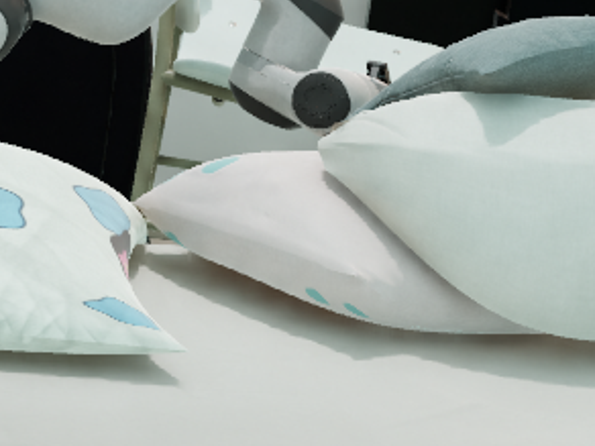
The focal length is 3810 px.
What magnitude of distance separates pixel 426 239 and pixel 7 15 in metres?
0.635

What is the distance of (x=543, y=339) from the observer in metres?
4.314

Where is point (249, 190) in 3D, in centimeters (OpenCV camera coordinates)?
(-5.4, -3.7, 428.6)

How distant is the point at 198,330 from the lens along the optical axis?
13.668ft

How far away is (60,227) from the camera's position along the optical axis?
411.0 cm

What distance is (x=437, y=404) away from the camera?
3994 mm

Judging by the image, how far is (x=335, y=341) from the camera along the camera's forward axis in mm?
4196

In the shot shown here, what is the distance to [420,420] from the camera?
3915 millimetres

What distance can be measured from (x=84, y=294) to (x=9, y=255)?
3.62 inches

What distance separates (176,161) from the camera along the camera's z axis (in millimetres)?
5317

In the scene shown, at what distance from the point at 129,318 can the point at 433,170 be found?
0.407 m

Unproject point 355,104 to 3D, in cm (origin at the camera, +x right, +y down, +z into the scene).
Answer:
(7.0, -14.3, 460.9)

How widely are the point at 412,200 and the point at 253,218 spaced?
196 mm

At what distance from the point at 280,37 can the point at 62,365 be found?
0.802m

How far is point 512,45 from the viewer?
420.5cm

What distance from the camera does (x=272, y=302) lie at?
432.3 cm

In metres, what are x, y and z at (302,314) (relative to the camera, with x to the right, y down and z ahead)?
(0.006, 0.103, 4.288)

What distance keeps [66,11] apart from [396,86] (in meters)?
0.427
